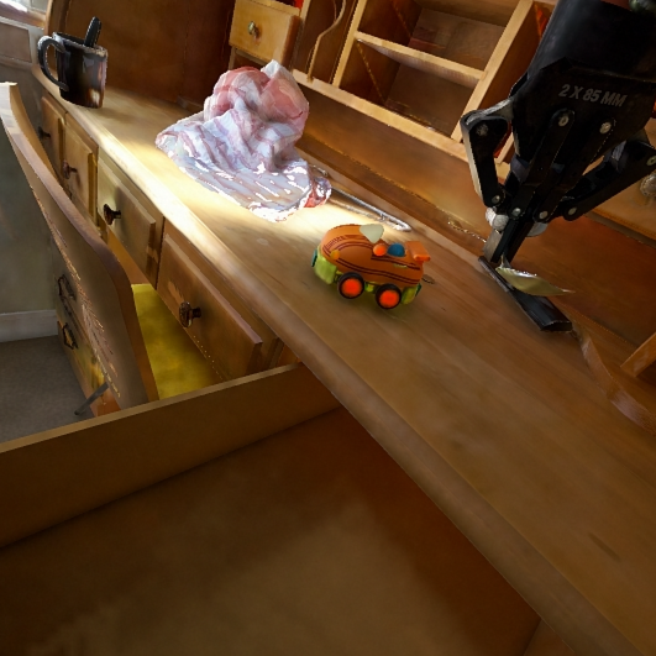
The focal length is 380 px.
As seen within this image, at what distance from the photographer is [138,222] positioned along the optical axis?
0.538m

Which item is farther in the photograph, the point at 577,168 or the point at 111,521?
the point at 111,521

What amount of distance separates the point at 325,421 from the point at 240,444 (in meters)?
0.124

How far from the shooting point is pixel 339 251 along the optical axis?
1.290 feet

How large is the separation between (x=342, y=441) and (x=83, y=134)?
684 millimetres

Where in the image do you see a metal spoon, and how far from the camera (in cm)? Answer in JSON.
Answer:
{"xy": [515, 279], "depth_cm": 26.2}

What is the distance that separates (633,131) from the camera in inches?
9.96

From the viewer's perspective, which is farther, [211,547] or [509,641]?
[509,641]

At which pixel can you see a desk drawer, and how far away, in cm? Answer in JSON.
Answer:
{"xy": [253, 35], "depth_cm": 81.4}

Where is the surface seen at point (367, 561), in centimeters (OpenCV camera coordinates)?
(3.6, 22.2, 34.7)

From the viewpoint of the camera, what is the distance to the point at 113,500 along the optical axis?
0.307 metres

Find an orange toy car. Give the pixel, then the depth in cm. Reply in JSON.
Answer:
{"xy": [368, 271], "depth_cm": 40.0}

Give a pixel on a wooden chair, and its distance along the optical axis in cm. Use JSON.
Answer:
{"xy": [69, 234], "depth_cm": 29.3}

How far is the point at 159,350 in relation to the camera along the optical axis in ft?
1.910

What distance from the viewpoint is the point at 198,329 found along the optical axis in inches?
18.04

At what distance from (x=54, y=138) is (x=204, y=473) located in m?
0.798

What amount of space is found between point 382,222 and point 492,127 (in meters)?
0.463

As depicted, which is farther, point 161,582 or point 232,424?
point 232,424

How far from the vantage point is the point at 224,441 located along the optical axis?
1.209 ft

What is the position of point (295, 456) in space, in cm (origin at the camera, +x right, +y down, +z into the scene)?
(-3.8, 14.6, 41.7)

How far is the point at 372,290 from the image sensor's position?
0.423 metres

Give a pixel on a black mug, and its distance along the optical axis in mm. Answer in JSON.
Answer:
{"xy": [79, 88], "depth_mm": 623}
